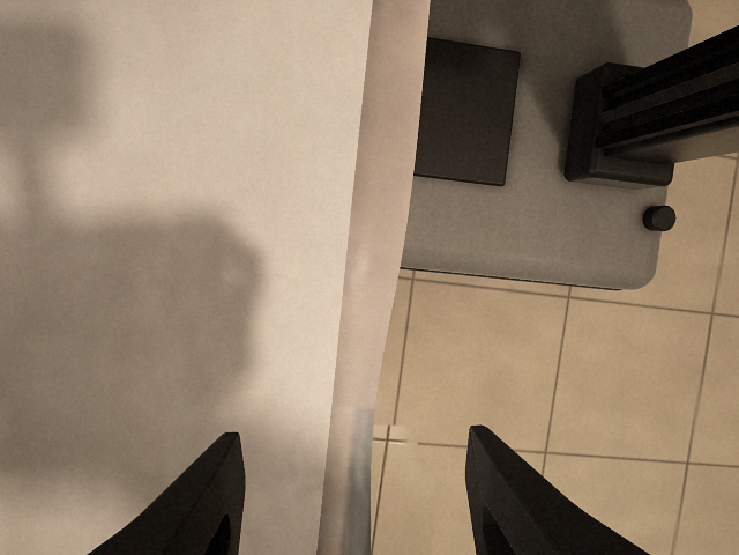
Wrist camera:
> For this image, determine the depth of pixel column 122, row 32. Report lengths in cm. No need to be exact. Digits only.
23
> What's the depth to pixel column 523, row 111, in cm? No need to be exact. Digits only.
85
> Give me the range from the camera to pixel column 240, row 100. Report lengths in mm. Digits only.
239
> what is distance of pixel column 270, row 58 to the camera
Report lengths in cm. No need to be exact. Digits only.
24
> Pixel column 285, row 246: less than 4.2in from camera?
Nope.
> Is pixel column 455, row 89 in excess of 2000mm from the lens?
Nope.
